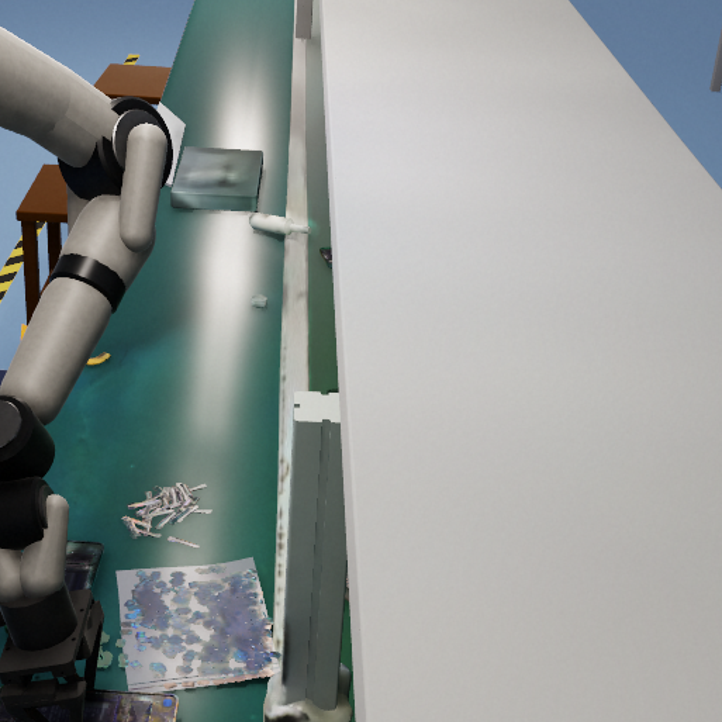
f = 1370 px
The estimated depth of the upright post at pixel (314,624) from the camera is 98 centimeters.
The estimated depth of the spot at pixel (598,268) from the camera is 106 centimeters.
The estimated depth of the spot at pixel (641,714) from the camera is 60 centimeters.
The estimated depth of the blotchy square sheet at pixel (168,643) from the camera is 130 centimeters.
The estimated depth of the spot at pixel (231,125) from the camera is 284 centimeters.
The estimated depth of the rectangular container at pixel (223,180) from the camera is 244 centimeters.
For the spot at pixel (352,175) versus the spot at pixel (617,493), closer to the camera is the spot at pixel (617,493).
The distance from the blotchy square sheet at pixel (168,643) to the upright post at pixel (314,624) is 37 centimeters.
